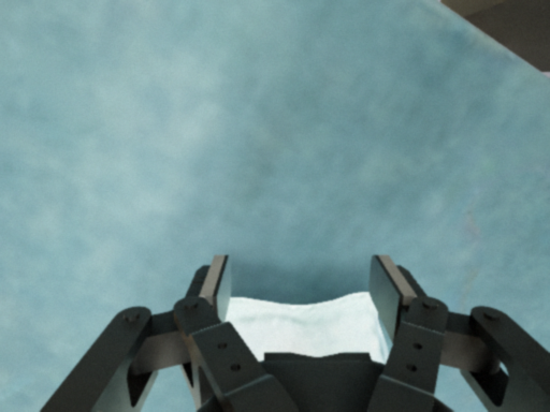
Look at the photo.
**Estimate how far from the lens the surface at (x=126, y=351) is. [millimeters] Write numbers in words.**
One hundred one millimetres

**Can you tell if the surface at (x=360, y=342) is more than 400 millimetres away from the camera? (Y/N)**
N

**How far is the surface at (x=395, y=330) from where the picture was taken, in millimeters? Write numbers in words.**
One hundred thirty-five millimetres

